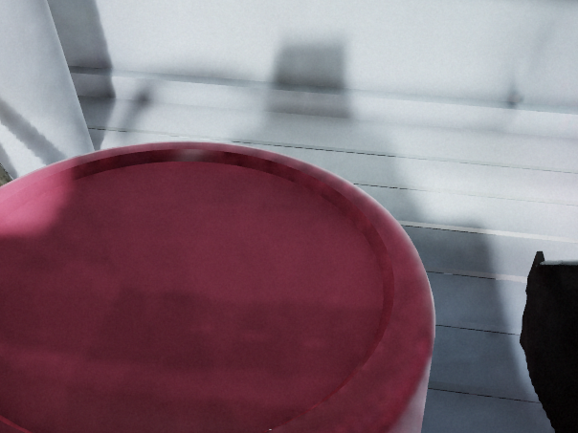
From the lens, the point at 249,116 is about 336 mm away.
The z-distance from the camera to the point at 55,372 is 60 mm.
Between the point at 389,267 and the point at 430,92, the one that lies farther from the camera is the point at 430,92.
The camera sees the point at 226,342 at a depth of 64 mm.
From the camera's viewpoint, the farther of the point at 55,119 and the point at 405,43 is the point at 405,43.
